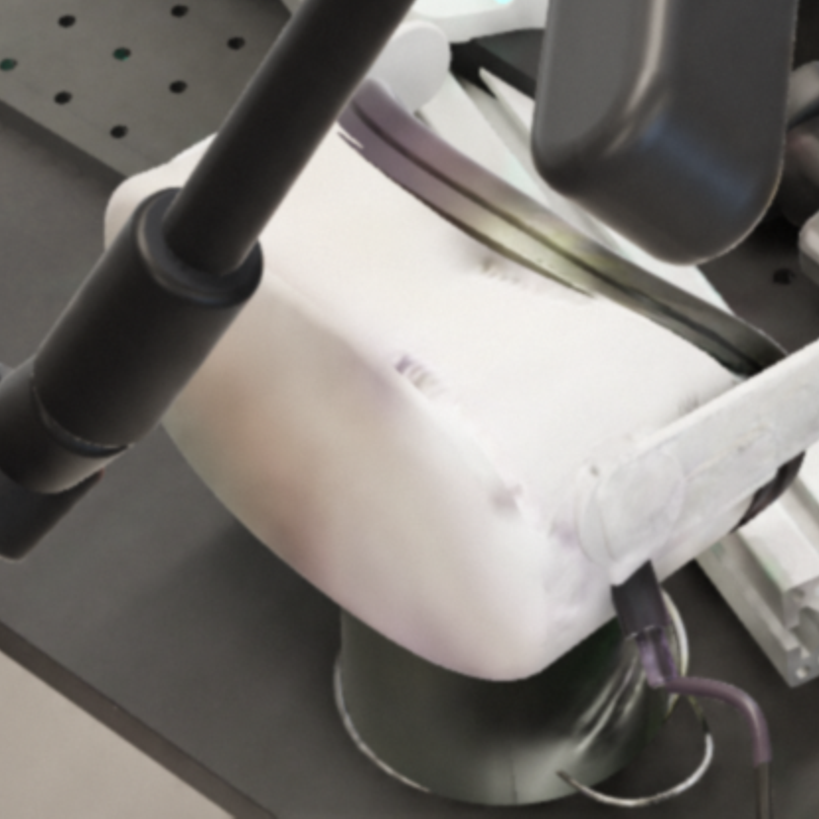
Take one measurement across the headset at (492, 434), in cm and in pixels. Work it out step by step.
Physical size ≈ 11.9 cm
Endpoints: (368, 625), (613, 250)
Size in the image = √((613 - 368)² + (625 - 250)²) = 448 px
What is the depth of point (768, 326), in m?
1.340
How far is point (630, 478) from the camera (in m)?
1.131
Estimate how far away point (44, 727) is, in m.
2.171
